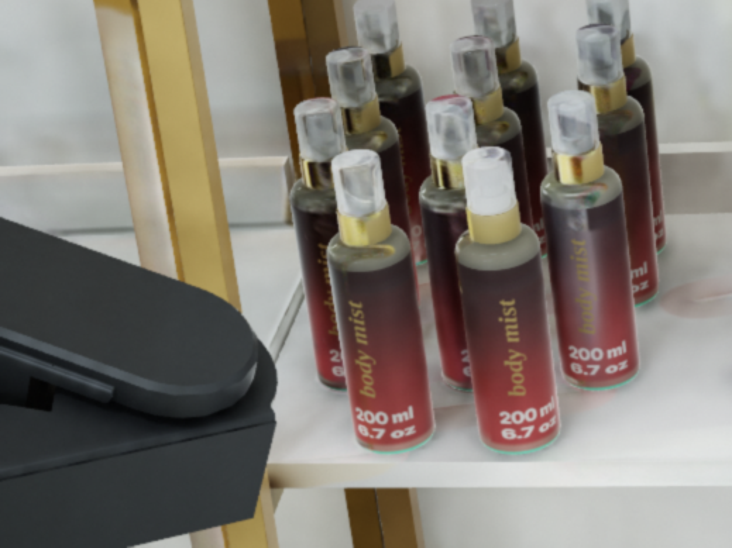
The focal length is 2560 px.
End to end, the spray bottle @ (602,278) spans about 0.6 ft.
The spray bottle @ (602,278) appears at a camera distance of 4.9 ft.
